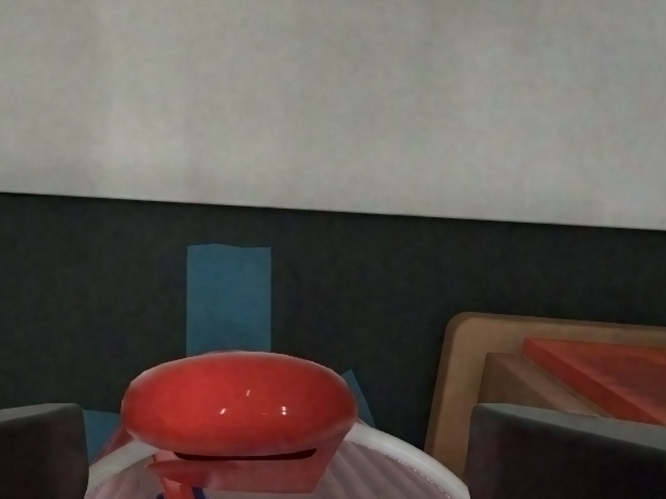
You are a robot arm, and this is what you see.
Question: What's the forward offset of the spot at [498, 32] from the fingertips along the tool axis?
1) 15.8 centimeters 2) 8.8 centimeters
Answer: 1)

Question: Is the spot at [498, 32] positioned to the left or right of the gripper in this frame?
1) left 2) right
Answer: 2)

